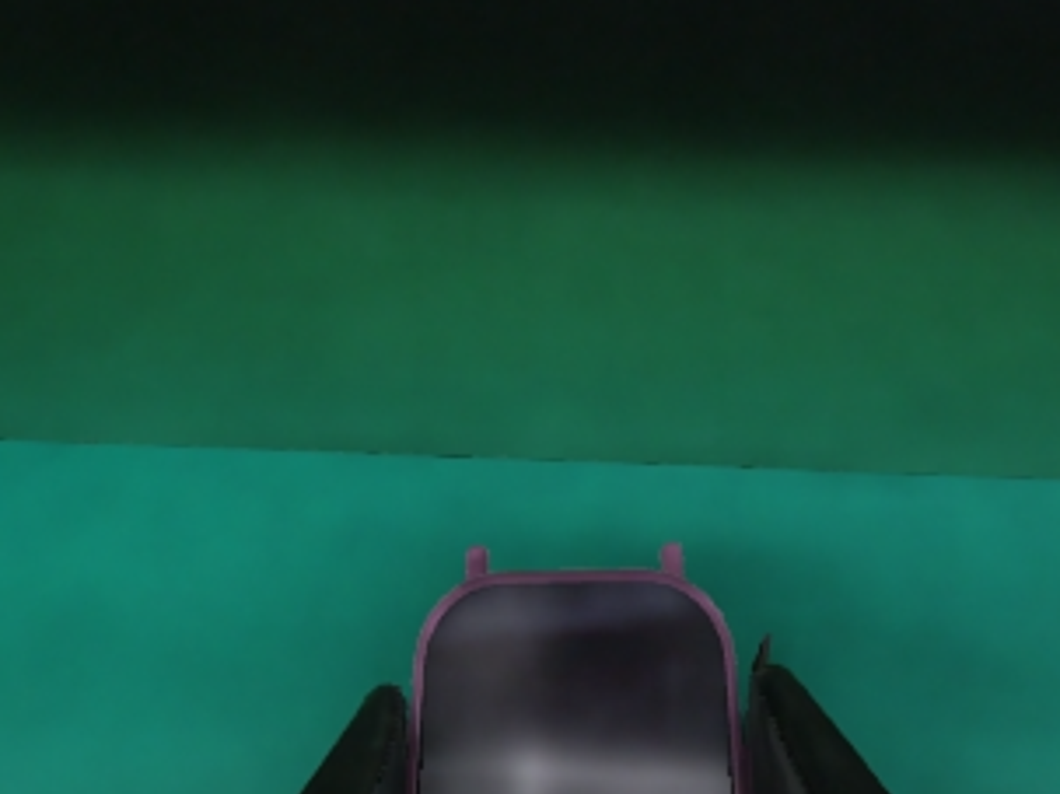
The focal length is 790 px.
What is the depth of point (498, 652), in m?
0.090
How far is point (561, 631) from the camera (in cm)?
9.1
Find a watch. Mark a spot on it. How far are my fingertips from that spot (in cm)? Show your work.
Where the fingertips would meet: at (581, 709), depth ≈ 9.5 cm
Watch: at (557, 736), depth ≈ 8.7 cm
Forward = object depth - fingertip depth = 8.7 - 9.5 = -0.8 cm
Right of the fingertips ≈ -0.2 cm
Down from the fingertips ≈ -0.1 cm
Straight-line distance = sqrt(forward^2 + right^2 + down^2) = sqrt((-0.8)^2 + (-0.2)^2 + (-0.1)^2) = 0.8 cm
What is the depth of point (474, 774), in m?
0.085
